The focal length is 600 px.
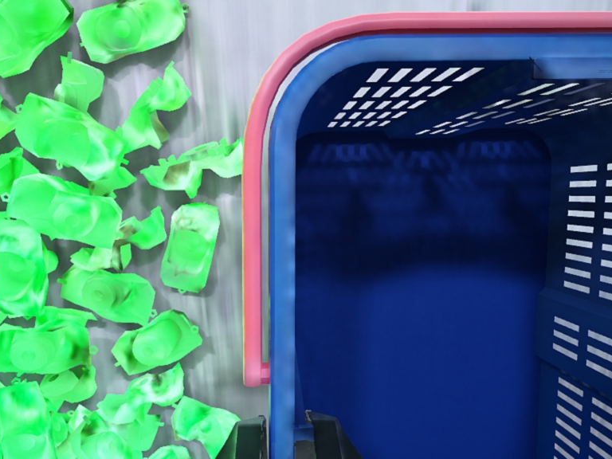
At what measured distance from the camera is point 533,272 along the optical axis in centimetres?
31.3

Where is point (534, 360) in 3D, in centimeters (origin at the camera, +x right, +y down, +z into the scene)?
(11.9, 6.8, 31.9)

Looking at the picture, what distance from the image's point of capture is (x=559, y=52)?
5.93 inches

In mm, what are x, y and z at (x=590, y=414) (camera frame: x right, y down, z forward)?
(131, 86, 284)

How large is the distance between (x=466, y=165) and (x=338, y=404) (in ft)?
0.45

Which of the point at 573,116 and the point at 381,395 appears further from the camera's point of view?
the point at 381,395

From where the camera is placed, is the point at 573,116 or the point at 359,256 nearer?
the point at 573,116

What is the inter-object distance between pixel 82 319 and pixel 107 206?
0.316ft

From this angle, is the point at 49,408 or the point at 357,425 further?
the point at 49,408

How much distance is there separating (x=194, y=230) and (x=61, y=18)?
0.436 ft

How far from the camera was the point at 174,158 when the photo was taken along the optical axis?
13.64 inches

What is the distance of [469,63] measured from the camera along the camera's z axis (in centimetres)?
15.7

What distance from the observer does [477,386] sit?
1.039 ft

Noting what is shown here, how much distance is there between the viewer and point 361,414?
0.31m

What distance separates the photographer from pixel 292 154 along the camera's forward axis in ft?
0.47

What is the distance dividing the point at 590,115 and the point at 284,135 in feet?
0.56

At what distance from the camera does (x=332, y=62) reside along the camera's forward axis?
14.3 centimetres

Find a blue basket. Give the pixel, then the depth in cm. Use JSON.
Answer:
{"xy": [361, 217], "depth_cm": 29.7}
